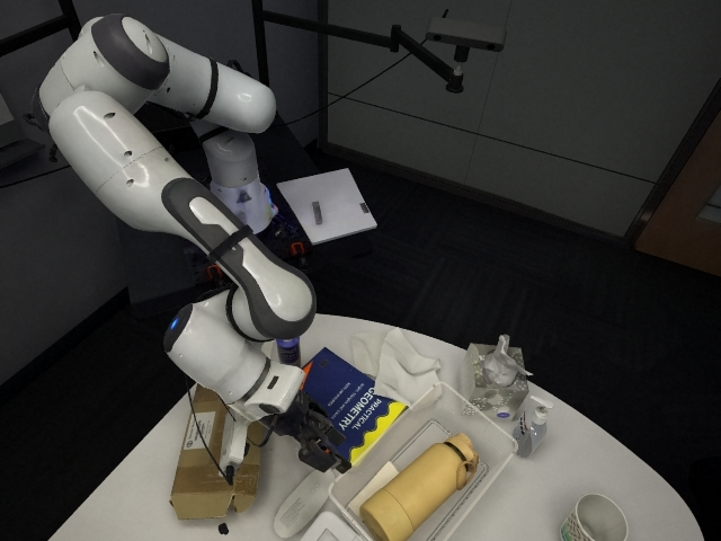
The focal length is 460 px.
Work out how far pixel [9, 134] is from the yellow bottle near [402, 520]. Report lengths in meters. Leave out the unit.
1.53
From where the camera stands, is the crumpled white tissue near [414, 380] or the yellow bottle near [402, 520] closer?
yellow bottle
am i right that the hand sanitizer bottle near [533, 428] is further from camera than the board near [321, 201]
No
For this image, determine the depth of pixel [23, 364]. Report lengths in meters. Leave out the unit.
1.76
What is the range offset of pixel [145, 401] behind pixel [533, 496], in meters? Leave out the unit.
0.87
